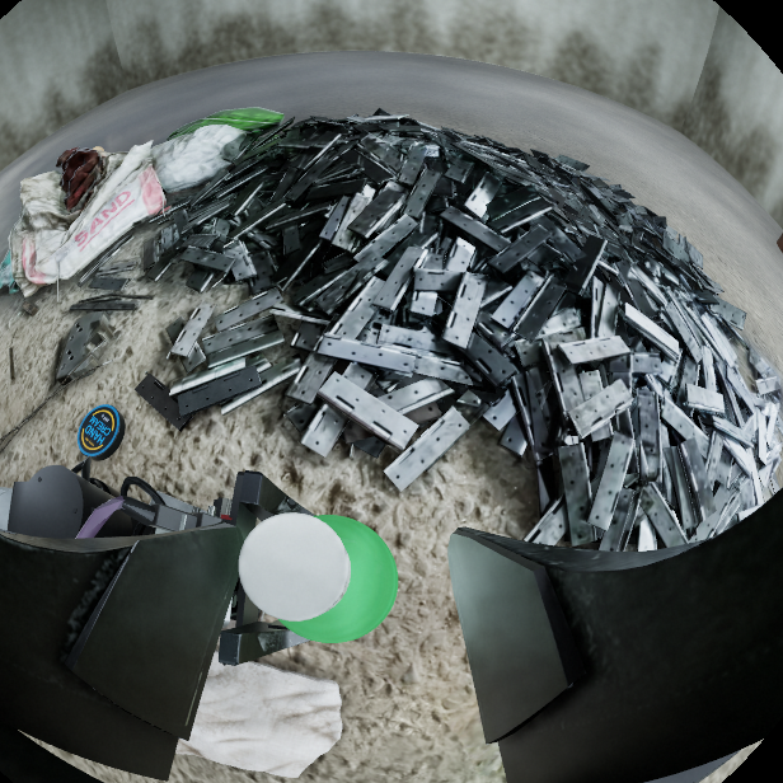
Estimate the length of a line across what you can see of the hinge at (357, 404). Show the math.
Physical span ≈ 12.0 cm
Edge pixels: (325, 383), (410, 438)
Apparent span = sqrt((410 - 325)^2 + (438 - 383)^2) = 101 px
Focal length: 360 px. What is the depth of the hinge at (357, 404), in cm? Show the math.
Depth = focal length * physical span / apparent span = 360 * 12.0 / 101 = 42.8 cm
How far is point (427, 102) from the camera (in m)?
1.307
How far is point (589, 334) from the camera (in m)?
0.467
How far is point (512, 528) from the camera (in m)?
0.385
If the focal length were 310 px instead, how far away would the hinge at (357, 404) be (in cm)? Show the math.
Depth = focal length * physical span / apparent span = 310 * 12.0 / 101 = 36.8 cm
